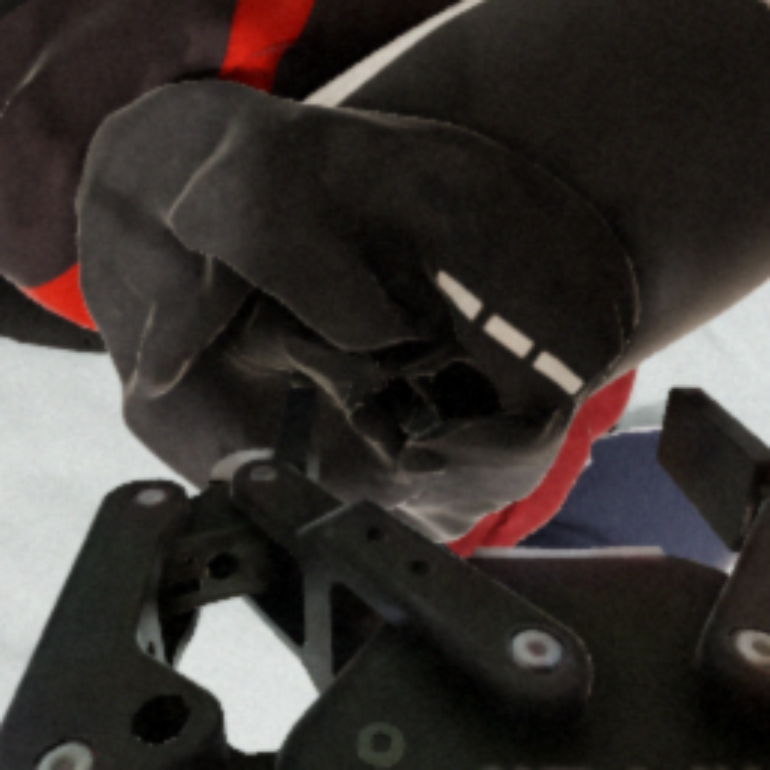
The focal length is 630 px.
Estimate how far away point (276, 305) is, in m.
0.189
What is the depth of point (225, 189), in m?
0.161
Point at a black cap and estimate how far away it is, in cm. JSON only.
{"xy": [678, 82], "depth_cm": 15.0}
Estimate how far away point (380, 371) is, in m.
0.172
